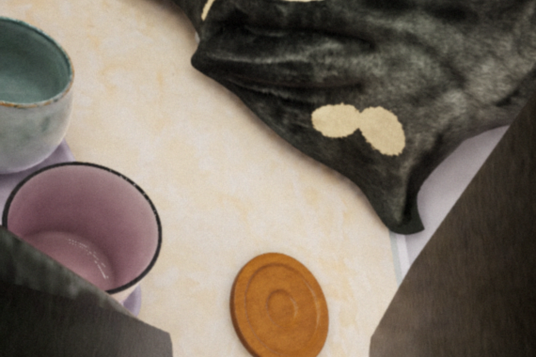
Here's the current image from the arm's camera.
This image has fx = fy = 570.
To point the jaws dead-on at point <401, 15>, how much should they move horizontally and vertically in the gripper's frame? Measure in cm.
Move the gripper 9.3 centimetres right and 2.8 centimetres up.

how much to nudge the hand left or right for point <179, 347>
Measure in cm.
Close to 9.5 centimetres left.

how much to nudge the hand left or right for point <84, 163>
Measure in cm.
Close to 13.0 centimetres left.

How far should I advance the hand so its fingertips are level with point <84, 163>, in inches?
About 10.6 inches along the axis.

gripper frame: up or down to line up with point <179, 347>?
Go down.

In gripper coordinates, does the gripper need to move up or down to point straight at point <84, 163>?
Go down.

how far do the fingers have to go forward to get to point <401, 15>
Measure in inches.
Around 17.3 inches to go.

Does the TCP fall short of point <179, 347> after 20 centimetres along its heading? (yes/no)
yes

